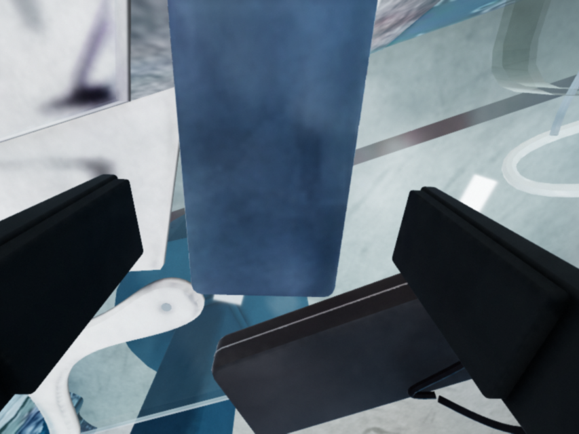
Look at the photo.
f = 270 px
Operator: Should the arm shift up or down, in the image from its camera, to be aimed at the black cable at (x=425, y=383)? Reply in plain English.
Robot: Shift down, then it points at the black cable at (x=425, y=383).
Operator: In the robot's wrist image, does the tool tip move up or down to aim at the spot at (x=364, y=296)? Reply in plain English.
Robot: Nudge it down.
Operator: Could you tell me the side and height adjustment to line the gripper up with the dark blue box at (x=257, y=178)? Reply in plain English.
Robot: Needs 0.5 cm to the left and 0.3 cm up to point at the dark blue box at (x=257, y=178).
Operator: Give the end-effector-frame move to the spot at (x=37, y=390), all three parts. Reply in plain English.
Robot: You'd move 13.6 cm to the left, 12.4 cm down and 3.3 cm forward.
Operator: Which side would I find the spot at (x=229, y=368) on relative to my fingers, left or right? Reply in plain English.
Robot: Confirmed: left.
Operator: which way to nudge the arm for the black cable at (x=425, y=383), left or right
Reply in plain English.
Robot: Hmm, right.
